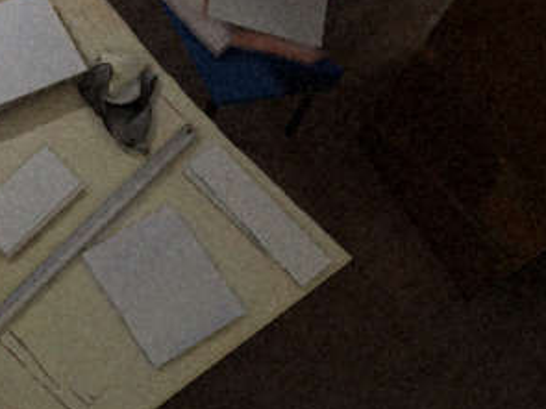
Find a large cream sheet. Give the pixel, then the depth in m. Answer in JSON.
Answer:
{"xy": [87, 350], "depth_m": 1.932}

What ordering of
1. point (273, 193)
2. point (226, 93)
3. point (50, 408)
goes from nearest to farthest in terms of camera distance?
point (50, 408)
point (273, 193)
point (226, 93)

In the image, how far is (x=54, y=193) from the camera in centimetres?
201.4

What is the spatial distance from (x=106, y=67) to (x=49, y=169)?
0.775 ft

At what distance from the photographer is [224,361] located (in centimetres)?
273.1

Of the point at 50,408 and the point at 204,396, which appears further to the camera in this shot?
the point at 204,396

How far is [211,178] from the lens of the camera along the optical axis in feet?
6.892

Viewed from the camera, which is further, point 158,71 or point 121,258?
point 158,71

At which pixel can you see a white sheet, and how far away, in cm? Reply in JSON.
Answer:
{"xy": [161, 261], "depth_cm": 201.7}

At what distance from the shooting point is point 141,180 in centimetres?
206.3

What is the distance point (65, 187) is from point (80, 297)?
8.36 inches

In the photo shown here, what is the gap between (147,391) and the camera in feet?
6.333

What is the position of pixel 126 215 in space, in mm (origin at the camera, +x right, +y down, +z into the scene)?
(-279, 21, 2040)

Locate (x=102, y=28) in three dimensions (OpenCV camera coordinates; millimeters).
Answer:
(-346, -356, 2169)

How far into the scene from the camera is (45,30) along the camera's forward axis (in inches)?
82.39

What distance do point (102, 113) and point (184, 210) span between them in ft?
0.797

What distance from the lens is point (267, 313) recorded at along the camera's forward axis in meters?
2.034

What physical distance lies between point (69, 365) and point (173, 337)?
192 mm

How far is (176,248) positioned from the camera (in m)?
2.033
